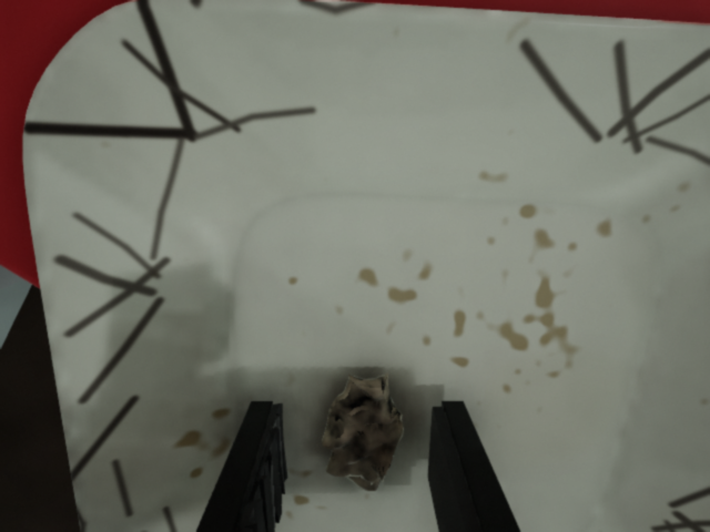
From where the picture was taken, the food scraps near (363, 456) is about 13.4 centimetres away.
From where the picture was taken, pixel (617, 41) is about 9.1 centimetres away.
In the real scene, the food scraps near (363, 456) and pixel (173, 58) are separated by 12.0 centimetres, point to point.
Pixel (168, 483) lies at roughly 13.6 centimetres from the camera.
The distance from pixel (80, 421) to pixel (617, 41) is 16.1 centimetres.
